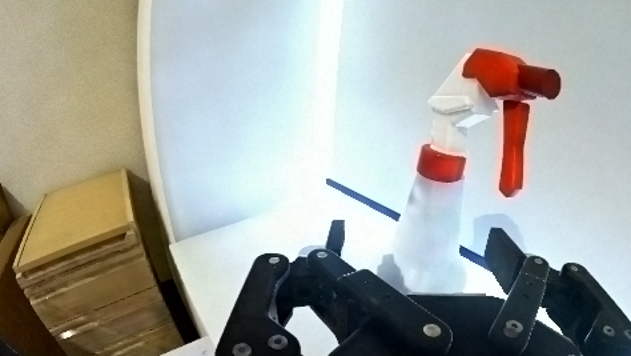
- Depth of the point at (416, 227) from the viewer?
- roughly 198 mm
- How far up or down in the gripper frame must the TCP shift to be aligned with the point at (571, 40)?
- 168 mm up
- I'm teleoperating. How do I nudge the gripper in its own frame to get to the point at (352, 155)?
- 60 mm left / 47 mm down / 433 mm forward
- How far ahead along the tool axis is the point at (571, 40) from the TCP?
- roughly 157 mm
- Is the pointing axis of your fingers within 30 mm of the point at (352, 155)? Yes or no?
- no
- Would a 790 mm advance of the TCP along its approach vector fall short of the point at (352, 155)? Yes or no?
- no
